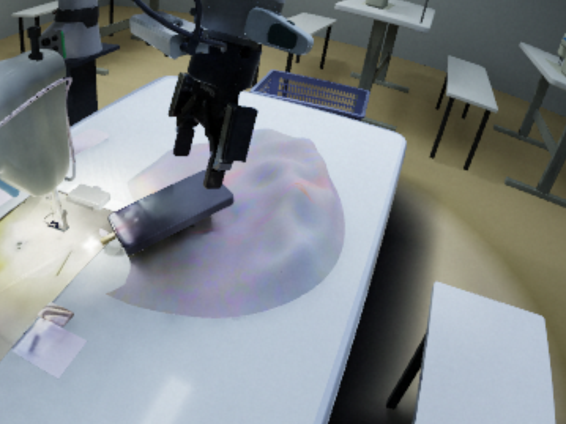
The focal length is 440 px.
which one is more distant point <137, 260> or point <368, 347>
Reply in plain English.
Between point <137, 260> and point <368, 347>, the greater distance from the camera belongs to point <368, 347>.
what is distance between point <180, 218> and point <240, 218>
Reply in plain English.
The actual distance between point <180, 218> and point <240, 218> is close to 3.2 inches.
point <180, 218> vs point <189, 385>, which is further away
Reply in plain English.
From the camera's viewpoint, the farther of point <180, 218> and point <189, 385> is point <180, 218>.
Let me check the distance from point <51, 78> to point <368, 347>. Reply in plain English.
The distance from point <51, 78> to point <368, 347> is 47.8 inches.
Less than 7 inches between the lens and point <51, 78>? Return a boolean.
False
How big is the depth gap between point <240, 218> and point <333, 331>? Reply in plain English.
In this image, point <240, 218> is behind point <333, 331> by roughly 4.5 inches.
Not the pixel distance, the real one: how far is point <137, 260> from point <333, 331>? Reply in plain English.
The distance separating point <137, 260> and point <333, 331> is roughly 9.3 inches.
